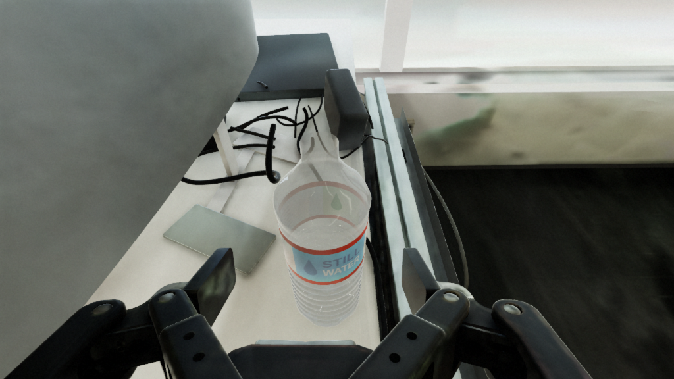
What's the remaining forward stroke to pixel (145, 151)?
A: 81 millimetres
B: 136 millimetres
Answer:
A
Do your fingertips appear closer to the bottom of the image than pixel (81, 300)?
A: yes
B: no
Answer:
B
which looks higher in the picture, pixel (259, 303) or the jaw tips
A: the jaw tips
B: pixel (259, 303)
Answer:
A
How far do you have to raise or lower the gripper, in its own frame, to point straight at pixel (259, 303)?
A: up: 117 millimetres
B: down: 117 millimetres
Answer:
B
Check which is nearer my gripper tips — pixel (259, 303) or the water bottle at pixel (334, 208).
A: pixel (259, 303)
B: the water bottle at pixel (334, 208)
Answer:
B
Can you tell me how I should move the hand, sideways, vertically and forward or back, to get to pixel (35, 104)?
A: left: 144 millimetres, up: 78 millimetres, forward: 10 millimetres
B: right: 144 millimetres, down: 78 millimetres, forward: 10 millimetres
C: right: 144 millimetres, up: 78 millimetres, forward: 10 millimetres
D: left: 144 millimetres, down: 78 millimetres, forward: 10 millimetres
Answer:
A
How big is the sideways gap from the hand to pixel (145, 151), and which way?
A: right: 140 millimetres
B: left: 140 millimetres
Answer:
B
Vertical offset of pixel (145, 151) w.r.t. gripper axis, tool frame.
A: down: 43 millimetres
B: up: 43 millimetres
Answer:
B
